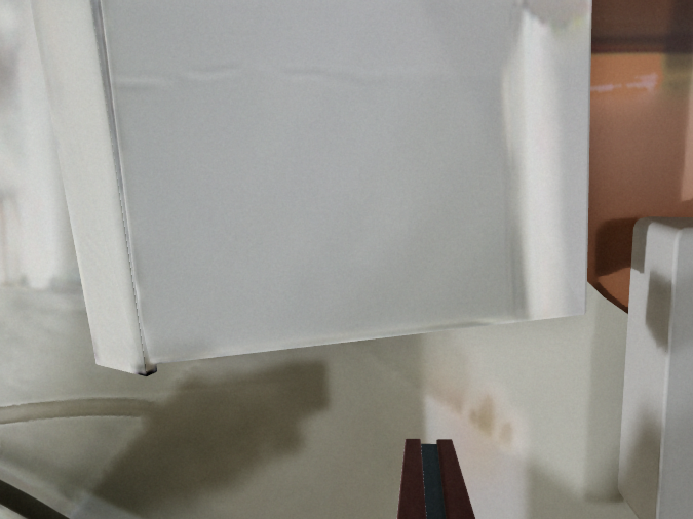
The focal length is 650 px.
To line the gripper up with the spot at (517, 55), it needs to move 28 mm right.
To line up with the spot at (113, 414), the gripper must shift left.
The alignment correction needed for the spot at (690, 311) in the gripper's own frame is 95 mm right and 27 mm up.
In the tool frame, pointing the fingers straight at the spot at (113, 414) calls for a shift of 123 mm left and 25 mm down.
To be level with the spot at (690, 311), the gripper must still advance 60 mm.
